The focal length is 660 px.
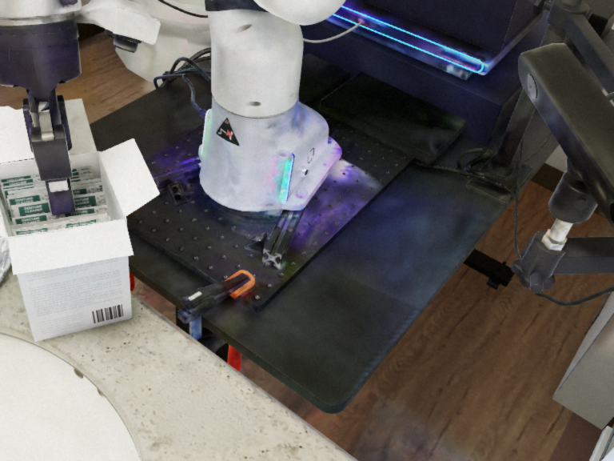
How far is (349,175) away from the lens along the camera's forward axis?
1.021 metres

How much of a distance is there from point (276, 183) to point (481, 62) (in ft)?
1.419

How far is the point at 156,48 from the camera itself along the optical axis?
2.425 meters

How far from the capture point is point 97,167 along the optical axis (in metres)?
0.683

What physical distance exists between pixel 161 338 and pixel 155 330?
14mm

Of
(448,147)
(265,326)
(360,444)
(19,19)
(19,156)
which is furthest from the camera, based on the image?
(360,444)

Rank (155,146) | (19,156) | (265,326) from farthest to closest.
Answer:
(155,146), (265,326), (19,156)

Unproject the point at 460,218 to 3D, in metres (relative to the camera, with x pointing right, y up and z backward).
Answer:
(0.233, 0.018, -0.999)

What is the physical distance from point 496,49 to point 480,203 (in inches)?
10.16

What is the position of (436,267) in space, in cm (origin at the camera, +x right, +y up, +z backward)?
(18.0, -5.2, -92.0)

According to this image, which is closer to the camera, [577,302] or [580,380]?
[577,302]

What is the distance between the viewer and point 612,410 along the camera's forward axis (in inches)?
63.69

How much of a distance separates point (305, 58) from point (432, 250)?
479mm

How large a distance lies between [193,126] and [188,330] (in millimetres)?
330

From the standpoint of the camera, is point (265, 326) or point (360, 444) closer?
point (265, 326)

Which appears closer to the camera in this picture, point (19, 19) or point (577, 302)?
point (19, 19)

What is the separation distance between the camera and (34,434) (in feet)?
2.369

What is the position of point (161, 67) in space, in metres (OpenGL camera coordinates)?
(-0.548, 0.611, -2.479)

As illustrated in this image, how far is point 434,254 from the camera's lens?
0.939m

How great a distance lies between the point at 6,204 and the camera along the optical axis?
2.138 ft

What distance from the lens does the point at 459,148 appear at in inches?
44.31

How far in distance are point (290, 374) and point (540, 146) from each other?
0.657 metres

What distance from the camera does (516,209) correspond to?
102.8 cm
